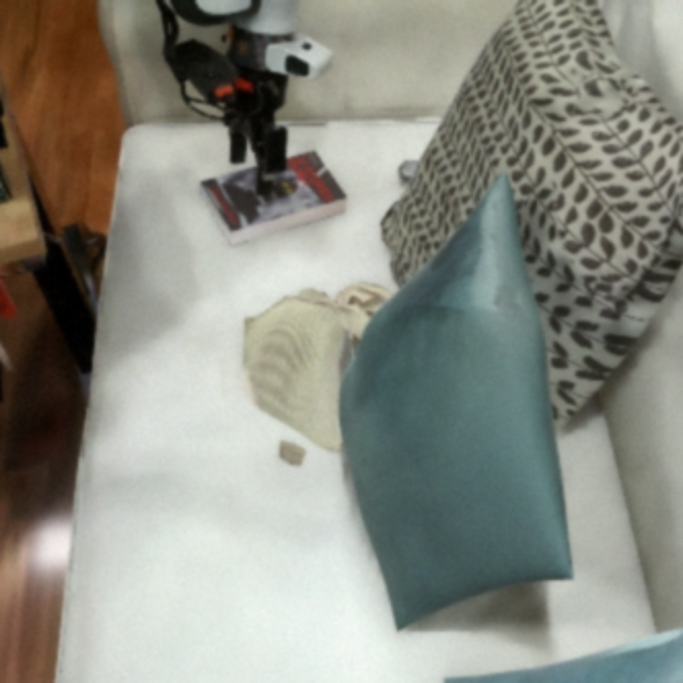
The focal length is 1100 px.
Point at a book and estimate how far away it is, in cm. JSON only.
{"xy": [284, 208], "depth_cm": 148.7}
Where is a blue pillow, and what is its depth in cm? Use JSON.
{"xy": [455, 367], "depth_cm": 105.8}
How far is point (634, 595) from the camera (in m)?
1.25
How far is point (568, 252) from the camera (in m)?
1.12
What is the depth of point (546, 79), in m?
1.14
